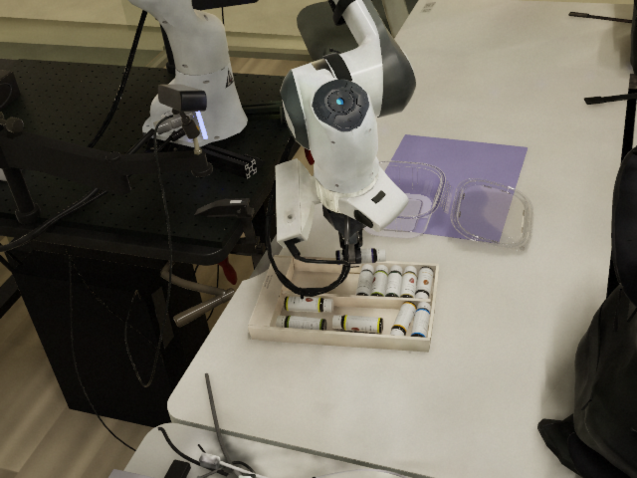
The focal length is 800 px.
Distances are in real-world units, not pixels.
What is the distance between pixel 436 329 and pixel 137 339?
0.873 metres

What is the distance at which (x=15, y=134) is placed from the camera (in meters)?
1.403

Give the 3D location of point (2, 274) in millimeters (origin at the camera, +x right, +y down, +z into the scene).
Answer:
(-1048, 117, 2664)

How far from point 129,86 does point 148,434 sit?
1.080 m

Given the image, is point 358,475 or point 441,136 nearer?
point 358,475

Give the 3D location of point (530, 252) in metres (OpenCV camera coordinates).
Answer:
(0.361, 0.023, 1.373)

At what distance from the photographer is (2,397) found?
87.28 inches

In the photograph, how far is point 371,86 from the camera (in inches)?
41.37

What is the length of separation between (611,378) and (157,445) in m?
0.608

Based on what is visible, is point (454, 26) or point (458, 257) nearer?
point (458, 257)

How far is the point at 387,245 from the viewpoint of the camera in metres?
1.426

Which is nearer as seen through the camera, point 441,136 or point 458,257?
point 458,257

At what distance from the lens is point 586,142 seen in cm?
162.8

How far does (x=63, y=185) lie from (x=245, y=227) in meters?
0.408

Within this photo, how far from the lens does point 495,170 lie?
5.171 feet

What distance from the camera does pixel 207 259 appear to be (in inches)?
55.96

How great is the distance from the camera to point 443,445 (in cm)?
107.3
